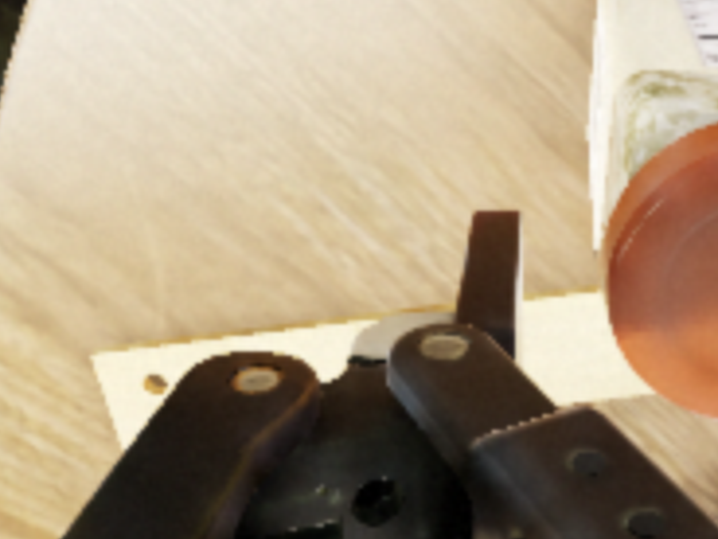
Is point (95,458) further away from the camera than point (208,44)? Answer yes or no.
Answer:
yes
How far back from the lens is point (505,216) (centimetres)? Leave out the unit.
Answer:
15.8
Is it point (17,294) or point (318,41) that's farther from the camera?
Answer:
point (17,294)
